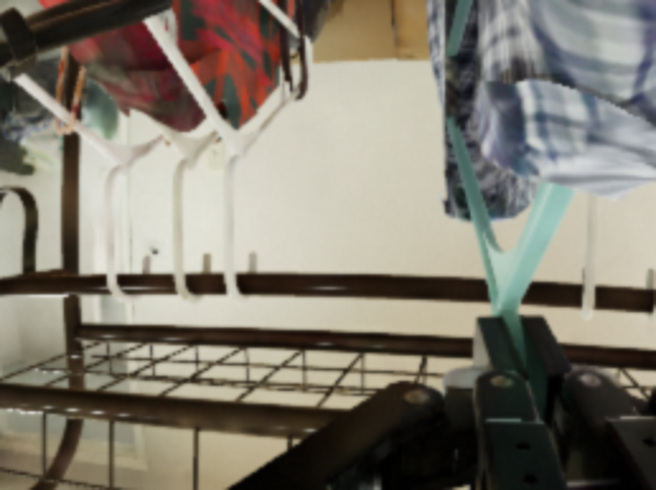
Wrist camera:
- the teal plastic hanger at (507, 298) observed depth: 0.158 metres.
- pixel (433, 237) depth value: 2.097 metres.
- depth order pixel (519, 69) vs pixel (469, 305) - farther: Pixel (469, 305).
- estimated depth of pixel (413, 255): 2.116 metres.
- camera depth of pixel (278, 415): 0.307 metres.
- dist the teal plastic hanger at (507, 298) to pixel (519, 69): 0.083 metres.
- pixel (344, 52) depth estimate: 2.002 metres.
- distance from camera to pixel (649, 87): 0.064 metres.
